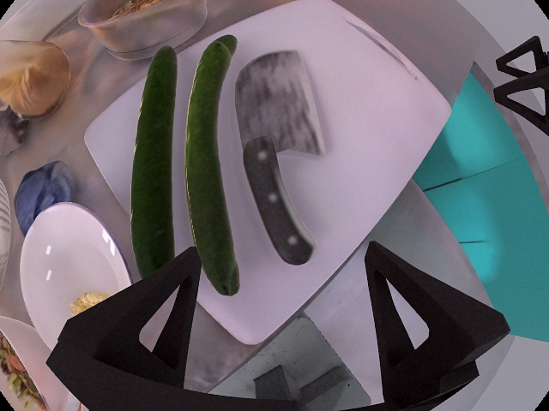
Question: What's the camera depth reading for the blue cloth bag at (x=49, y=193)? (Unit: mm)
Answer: 163 millimeters.

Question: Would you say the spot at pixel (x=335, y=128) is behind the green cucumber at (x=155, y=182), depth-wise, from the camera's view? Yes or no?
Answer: Yes.

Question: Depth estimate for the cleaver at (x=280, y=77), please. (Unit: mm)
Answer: 234 millimeters.

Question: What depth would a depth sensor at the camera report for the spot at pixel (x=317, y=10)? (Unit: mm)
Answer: 280 millimeters.

